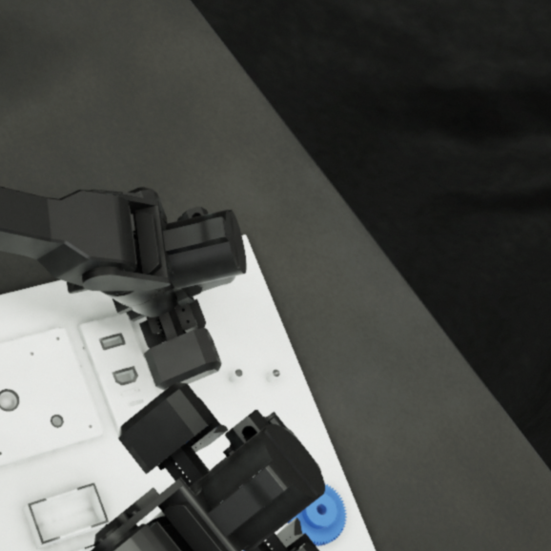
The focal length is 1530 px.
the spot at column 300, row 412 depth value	1.5 meters
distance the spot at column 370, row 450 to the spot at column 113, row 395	0.3 meters
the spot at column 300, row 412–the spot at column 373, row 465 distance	0.1 meters
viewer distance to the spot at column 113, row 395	1.4 meters
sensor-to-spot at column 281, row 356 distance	1.5 meters
